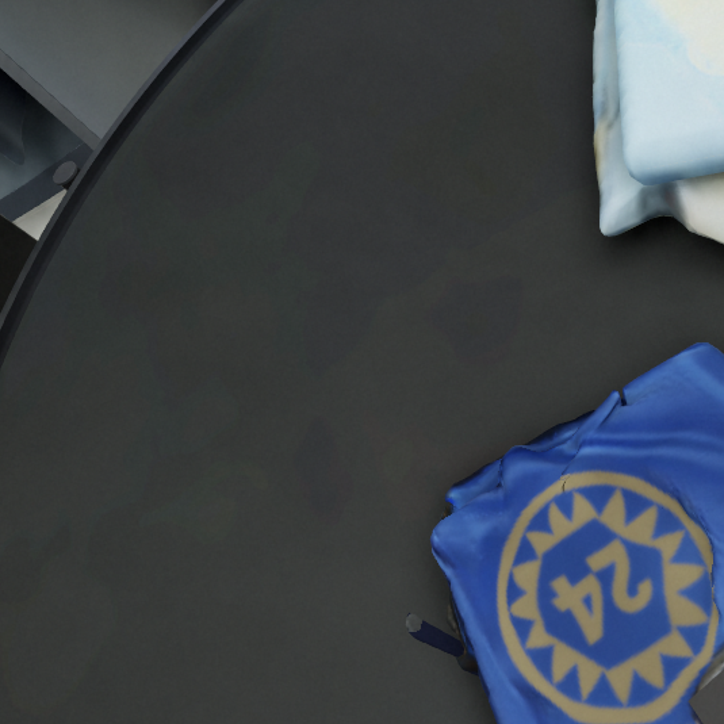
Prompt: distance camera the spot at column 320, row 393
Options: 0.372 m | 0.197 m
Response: 0.372 m

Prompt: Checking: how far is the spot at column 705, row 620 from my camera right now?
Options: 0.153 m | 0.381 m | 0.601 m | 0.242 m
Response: 0.242 m

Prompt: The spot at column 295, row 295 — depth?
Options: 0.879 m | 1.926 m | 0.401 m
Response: 0.401 m

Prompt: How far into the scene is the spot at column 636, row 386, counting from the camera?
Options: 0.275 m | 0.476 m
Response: 0.275 m

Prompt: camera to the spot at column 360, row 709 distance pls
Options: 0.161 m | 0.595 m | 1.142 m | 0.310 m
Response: 0.310 m

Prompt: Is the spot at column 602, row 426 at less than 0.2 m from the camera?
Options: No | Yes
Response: No

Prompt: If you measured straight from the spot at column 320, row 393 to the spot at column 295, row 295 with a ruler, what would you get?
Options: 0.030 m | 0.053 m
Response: 0.053 m

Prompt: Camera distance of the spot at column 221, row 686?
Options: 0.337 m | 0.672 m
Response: 0.337 m

